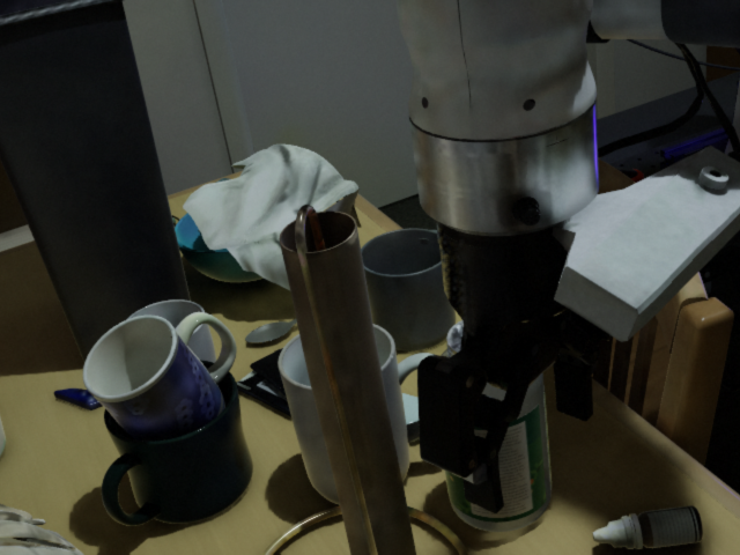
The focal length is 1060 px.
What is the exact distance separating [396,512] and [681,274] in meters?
0.324

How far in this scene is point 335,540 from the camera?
80.7cm

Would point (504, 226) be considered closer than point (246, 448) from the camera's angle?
Yes

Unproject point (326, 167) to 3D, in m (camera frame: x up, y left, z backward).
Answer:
(0.114, 0.045, -1.098)

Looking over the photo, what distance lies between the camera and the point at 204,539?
829 millimetres

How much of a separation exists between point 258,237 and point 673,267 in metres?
0.660

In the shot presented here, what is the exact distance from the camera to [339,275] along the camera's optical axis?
0.605 metres

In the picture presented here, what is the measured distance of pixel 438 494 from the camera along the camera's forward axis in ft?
2.735

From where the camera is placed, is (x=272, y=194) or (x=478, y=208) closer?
(x=478, y=208)

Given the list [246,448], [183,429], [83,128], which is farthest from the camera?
[83,128]

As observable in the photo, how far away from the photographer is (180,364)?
2.596ft

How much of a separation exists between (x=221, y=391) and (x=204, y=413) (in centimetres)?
6.3

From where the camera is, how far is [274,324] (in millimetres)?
1068

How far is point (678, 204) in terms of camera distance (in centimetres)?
47.9

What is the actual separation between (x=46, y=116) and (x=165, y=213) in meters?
0.142

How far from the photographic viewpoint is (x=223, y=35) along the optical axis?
210.7cm

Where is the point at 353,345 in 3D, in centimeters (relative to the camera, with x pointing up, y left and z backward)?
(-4.0, 1.0, -63.2)
